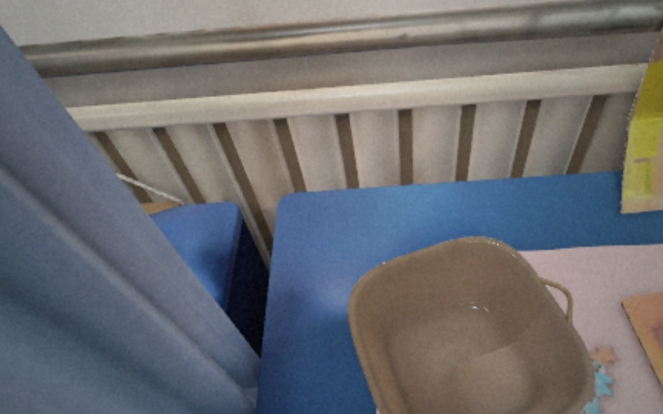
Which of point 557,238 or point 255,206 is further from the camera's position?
point 255,206

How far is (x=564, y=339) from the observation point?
1.379 feet

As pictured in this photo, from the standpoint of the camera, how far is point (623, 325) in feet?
1.608

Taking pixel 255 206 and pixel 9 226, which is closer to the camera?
pixel 9 226

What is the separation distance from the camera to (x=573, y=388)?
389mm

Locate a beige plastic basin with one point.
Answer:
[455,316]

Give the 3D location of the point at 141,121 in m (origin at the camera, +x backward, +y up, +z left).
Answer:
(-0.629, 0.109, 0.246)

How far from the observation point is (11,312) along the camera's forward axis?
241 millimetres

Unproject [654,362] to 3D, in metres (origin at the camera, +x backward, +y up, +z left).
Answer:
(-0.453, -0.165, -0.342)

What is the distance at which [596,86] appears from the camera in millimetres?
557

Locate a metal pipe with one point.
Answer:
(250,49)

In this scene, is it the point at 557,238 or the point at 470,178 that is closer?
the point at 557,238

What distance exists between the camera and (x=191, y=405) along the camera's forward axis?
42.9 cm

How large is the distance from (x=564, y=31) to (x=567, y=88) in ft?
0.272

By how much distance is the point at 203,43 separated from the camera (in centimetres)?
53.8

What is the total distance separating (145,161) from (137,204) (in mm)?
391

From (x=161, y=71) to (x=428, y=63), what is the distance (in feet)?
1.166

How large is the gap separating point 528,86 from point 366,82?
0.693ft

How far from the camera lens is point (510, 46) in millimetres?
591
